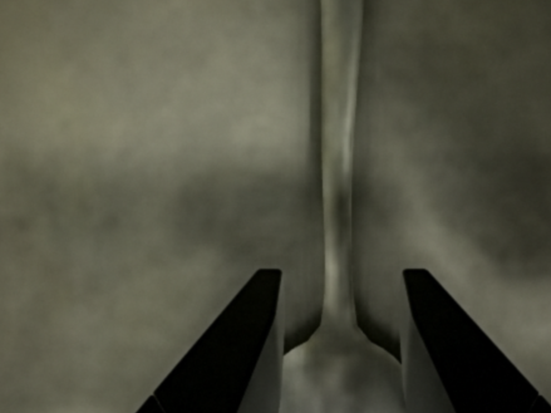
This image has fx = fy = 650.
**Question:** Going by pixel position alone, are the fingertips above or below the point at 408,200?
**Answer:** In the frame, the fingertips are below the point at 408,200.

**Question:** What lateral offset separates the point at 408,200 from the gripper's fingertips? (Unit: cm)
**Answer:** Roughly 1.4 centimeters right for the point at 408,200.

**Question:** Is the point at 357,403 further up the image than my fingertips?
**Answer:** No.

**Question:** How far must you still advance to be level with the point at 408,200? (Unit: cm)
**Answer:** 2.7 centimeters.

